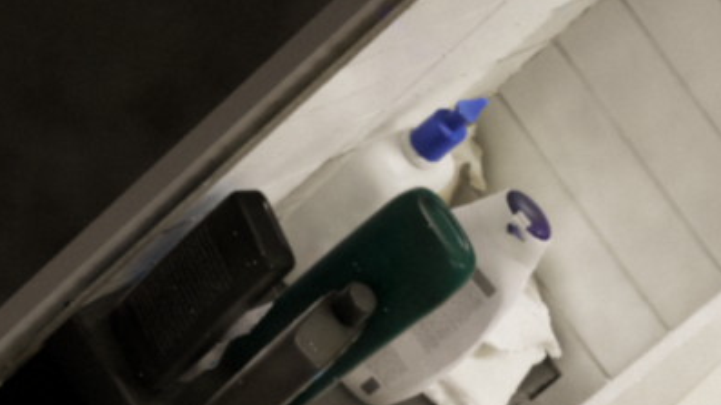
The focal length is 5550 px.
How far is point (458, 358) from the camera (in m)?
4.168
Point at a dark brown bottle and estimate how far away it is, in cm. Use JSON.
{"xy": [286, 356], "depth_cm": 398.8}
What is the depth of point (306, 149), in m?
4.071
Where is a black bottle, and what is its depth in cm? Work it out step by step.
Pixel: (215, 289)
Edges: (173, 245), (243, 316)
Size in pixels = sqrt((243 - 173)^2 + (316 - 245)^2) = 100 px
True size: about 7.3 cm
Distance = focal length * true size / size in pixels = 5550 * 7.3 / 100 = 405.1 cm
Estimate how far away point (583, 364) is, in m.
4.377
